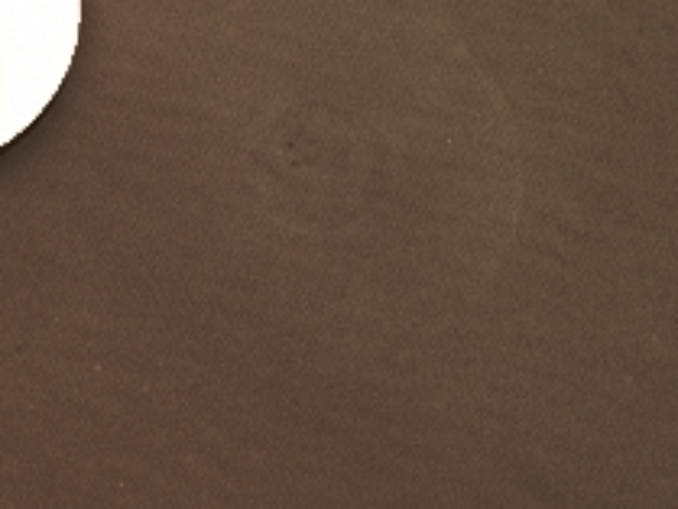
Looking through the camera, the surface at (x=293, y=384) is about 113.4 centimetres away.
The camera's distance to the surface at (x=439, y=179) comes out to 117.6 centimetres.
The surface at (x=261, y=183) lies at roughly 116.7 centimetres from the camera.
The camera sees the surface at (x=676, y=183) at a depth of 118.7 centimetres.
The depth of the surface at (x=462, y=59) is 119.9 centimetres.
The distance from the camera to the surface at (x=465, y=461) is 112.9 centimetres.
